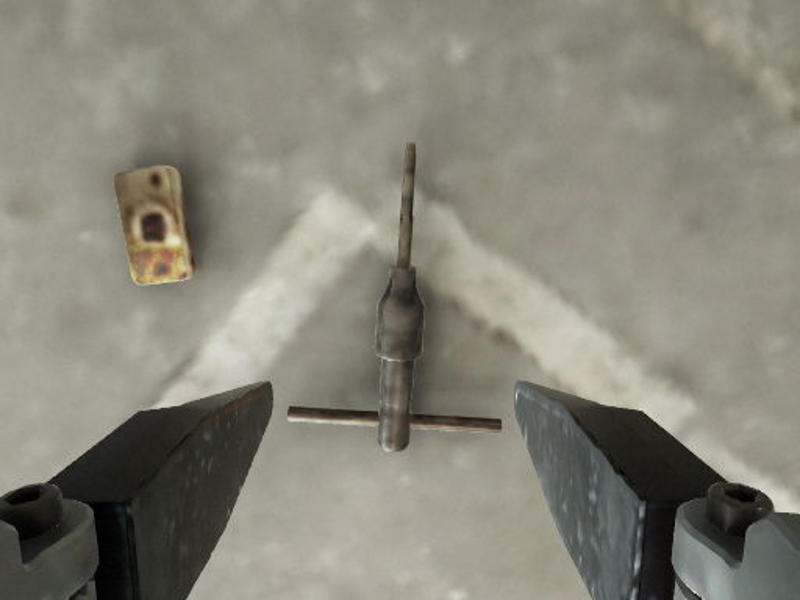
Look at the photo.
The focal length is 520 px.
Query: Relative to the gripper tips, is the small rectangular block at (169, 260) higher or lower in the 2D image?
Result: In the 2D image, the small rectangular block at (169, 260) appears higher than the gripper tips.
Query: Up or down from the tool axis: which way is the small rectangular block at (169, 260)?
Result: Go up.
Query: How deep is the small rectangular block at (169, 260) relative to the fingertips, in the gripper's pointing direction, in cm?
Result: 7.1 centimeters more.
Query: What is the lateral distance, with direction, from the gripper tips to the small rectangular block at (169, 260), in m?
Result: From here, 0.079 meters left.
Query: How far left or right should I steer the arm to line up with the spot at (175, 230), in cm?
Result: Should be 7.6 centimeters left.
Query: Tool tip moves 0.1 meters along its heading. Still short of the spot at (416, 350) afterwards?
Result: Nope.
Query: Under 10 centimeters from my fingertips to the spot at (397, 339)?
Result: Yep.
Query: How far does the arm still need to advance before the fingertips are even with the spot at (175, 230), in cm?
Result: Roughly 7.1 centimeters.
